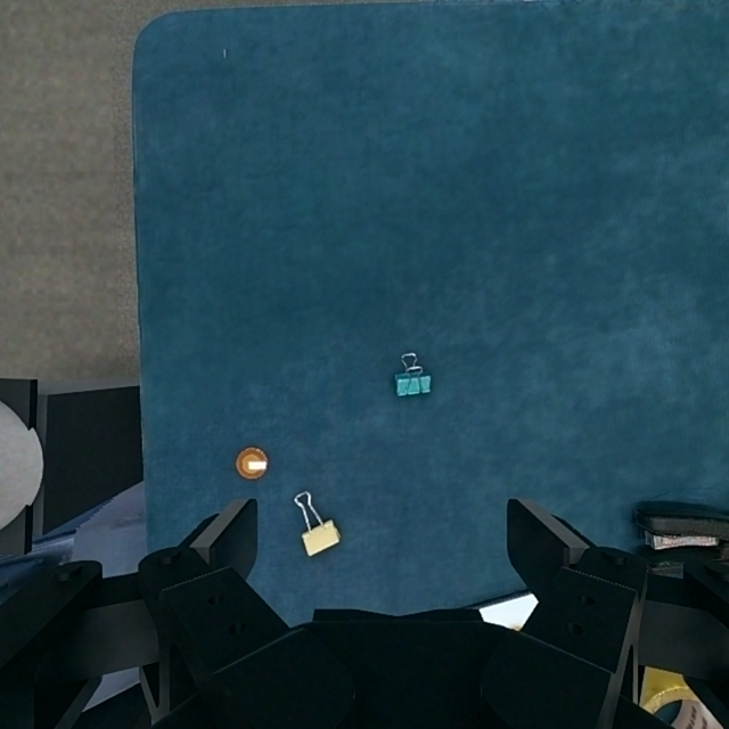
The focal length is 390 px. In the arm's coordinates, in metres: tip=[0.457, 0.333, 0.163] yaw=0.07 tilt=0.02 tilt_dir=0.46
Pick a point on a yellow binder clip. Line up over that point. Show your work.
Yellow binder clip: pixel (316, 539)
Spot straight below the gripper: (366, 419)
Offset right in the image ≈ -0.049 m
Offset up in the image ≈ -0.116 m
Image right, in the arm's axes = (cos(yaw), sin(yaw)) = (cos(0.07), sin(0.07)) = (0.998, 0.070)
Image up, in the arm's axes = (-sin(yaw), cos(yaw)) = (-0.070, 0.998)
Move = offset right × image right + offset up × image up = -0.049 × (0.998, 0.070) + (-0.116) × (-0.070, 0.998) = (-0.041, -0.119) m
Goal = tip + move = (0.457, 0.333) + (-0.041, -0.119) = (0.416, 0.214) m
Distance to move = √((-0.041)² + (-0.119)²) = 0.126 m
Lined up already (within 0.02 m)? 0.126 ≥ 0.02, so no
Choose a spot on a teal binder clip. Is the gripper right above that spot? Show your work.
Teal binder clip: pixel (412, 382)
Spot straight below the gripper: (366, 419)
Offset right in the image ≈ 0.044 m
Offset up in the image ≈ 0.037 m
Image right, in the arm's axes = (cos(yaw), sin(yaw)) = (cos(0.07), sin(0.07)) = (0.998, 0.070)
Image up, in the arm's axes = (-sin(yaw), cos(yaw)) = (-0.070, 0.998)
Move = offset right × image right + offset up × image up = 0.044 × (0.998, 0.070) + 0.037 × (-0.070, 0.998) = (0.041, 0.040) m
Goal = tip + move = (0.457, 0.333) + (0.041, 0.040) = (0.498, 0.373) m
Distance to move = √(0.041² + 0.040²) = 0.057 m
Lined up (within 0.02 m)? 0.057 ≥ 0.02, so no
